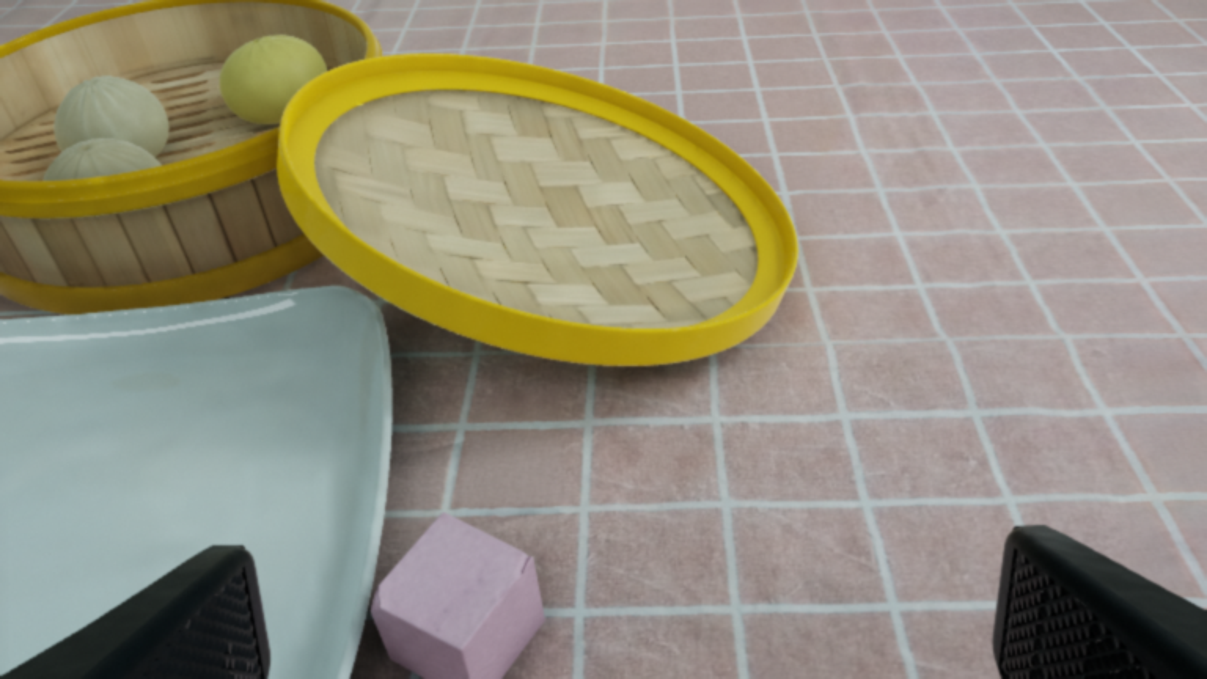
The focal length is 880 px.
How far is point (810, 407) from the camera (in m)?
0.333
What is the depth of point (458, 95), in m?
0.442
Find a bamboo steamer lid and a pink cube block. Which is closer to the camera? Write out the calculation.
Bamboo steamer lid: at (609, 253), depth ~ 38.5 cm
Pink cube block: at (462, 618), depth ~ 23.3 cm
Comparison: 23.3 < 38.5
Closer to the camera: pink cube block
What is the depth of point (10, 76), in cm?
47.6
